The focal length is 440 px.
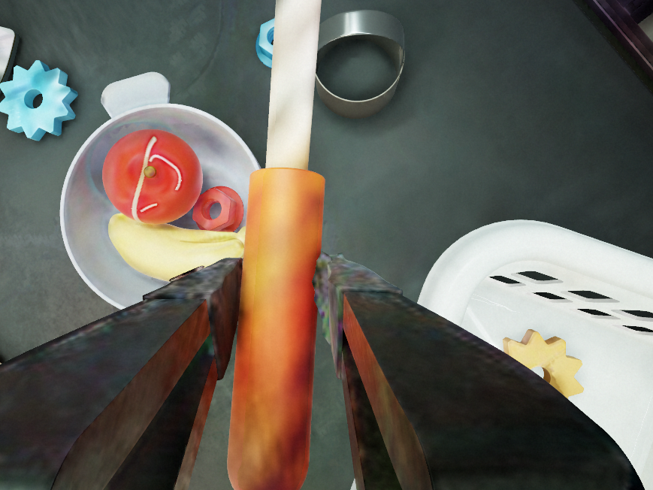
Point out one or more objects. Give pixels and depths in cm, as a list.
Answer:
- red toy tomato (143, 160): 23.2 cm
- knife (279, 358): 10.0 cm
- red nut (228, 195): 28.3 cm
- metallic cookie cutter (380, 28): 21.6 cm
- light blue toy gear (56, 84): 28.6 cm

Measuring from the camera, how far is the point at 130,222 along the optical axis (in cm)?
26.3

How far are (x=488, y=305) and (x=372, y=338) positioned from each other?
9.27 inches

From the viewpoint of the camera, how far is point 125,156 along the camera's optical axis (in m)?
0.231

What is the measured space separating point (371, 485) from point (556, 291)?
0.186 meters

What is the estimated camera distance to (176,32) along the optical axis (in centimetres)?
29.3

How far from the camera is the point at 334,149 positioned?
28.8cm

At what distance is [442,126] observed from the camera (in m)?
0.286

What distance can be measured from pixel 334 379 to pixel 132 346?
0.781ft

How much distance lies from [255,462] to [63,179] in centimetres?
27.6

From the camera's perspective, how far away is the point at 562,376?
268 millimetres

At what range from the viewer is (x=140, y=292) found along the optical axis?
0.874 ft

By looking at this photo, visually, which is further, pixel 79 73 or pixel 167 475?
pixel 79 73

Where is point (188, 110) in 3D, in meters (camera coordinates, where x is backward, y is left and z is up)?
(-0.238, 0.077, 0.075)

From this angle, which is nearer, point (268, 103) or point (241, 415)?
point (241, 415)

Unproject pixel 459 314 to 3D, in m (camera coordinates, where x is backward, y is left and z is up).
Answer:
(-0.172, -0.051, -0.027)

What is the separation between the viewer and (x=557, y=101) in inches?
11.15

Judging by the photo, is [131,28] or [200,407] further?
[131,28]
